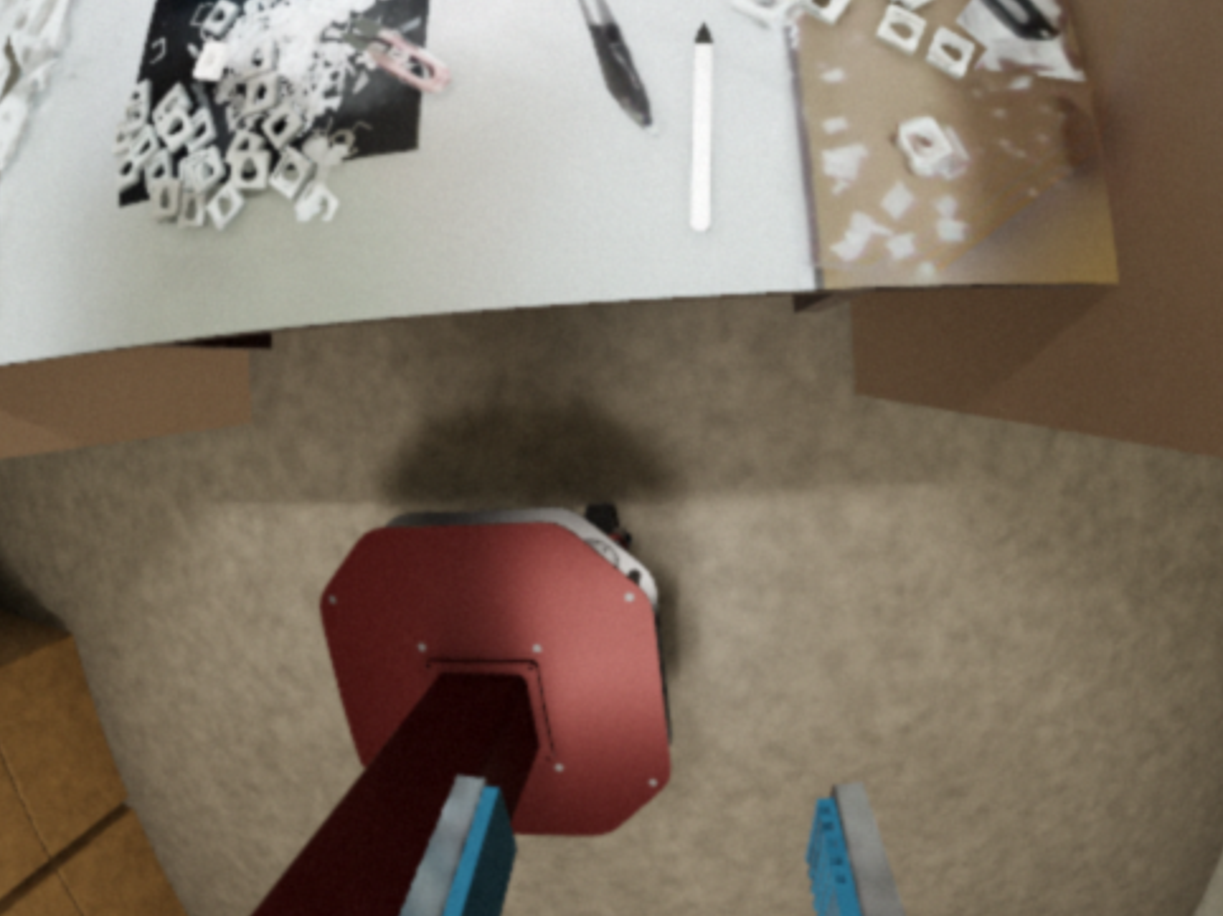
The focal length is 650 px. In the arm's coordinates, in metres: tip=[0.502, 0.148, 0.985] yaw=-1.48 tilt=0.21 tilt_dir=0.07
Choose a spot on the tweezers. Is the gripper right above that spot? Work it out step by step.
Tweezers: pixel (622, 67)
Spot straight below the gripper: (681, 415)
Offset right in the image ≈ -0.034 m
Offset up in the image ≈ 0.280 m
Image right, in the arm's axes = (cos(yaw), sin(yaw)) = (cos(-1.48), sin(-1.48)) = (0.091, -0.996)
Image up, in the arm's axes = (-sin(yaw), cos(yaw)) = (0.996, 0.091)
Move = offset right × image right + offset up × image up = -0.034 × (0.091, -0.996) + 0.280 × (0.996, 0.091) = (0.276, 0.059) m
Goal = tip + move = (0.502, 0.148) + (0.276, 0.059) = (0.778, 0.207) m
Length of the move = √(0.276² + 0.059²) = 0.282 m
Lined up (within 0.02 m)? 0.282 ≥ 0.02, so no
